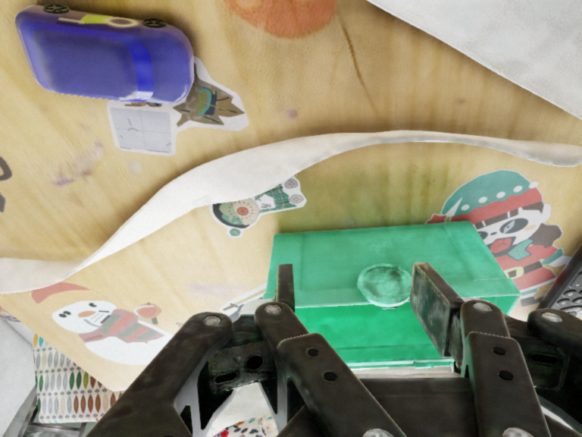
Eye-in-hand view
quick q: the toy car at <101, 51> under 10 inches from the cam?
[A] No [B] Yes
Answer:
B
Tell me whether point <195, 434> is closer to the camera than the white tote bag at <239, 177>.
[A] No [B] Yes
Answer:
B
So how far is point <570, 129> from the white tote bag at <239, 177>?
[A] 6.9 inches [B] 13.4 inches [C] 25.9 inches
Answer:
A
